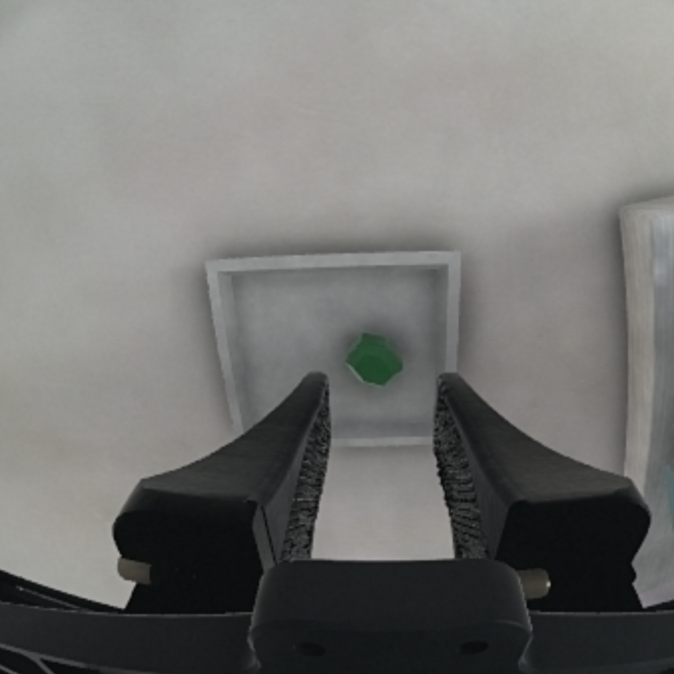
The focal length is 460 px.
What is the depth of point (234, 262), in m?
0.144
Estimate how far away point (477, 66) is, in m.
0.128
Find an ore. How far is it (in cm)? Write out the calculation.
Location: (367, 353)
Edges: (355, 342), (392, 379)
Apparent span = sqrt((392 - 355)^2 + (379 - 342)^2) = 52 px
True span ≈ 1.7 cm
Distance = focal length * true span / apparent span = 460 * 1.7 / 52 = 15.0 cm
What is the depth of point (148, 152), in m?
0.139
